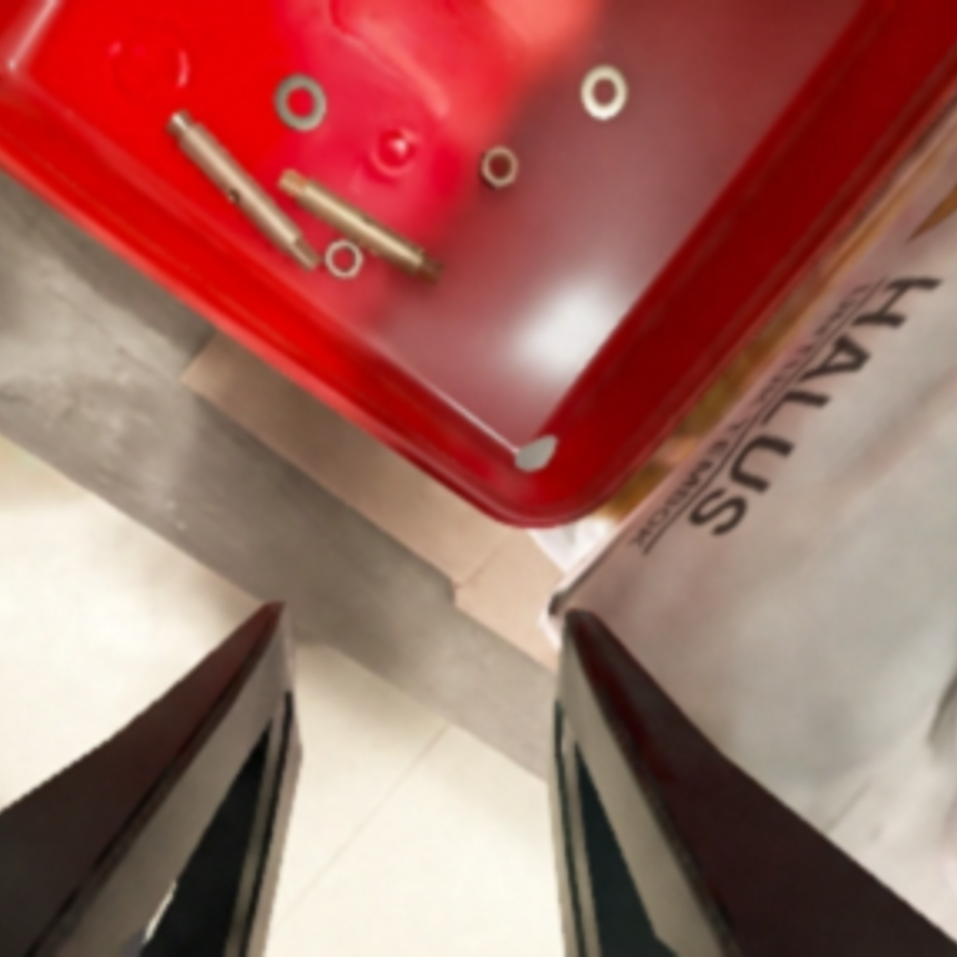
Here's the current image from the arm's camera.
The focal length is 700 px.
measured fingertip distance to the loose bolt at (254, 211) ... 17.5 centimetres
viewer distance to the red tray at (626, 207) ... 25.5 centimetres
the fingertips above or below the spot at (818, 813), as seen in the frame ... above
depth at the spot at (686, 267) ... 26.1 centimetres
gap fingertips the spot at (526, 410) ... 17.7 centimetres
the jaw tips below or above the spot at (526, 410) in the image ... below
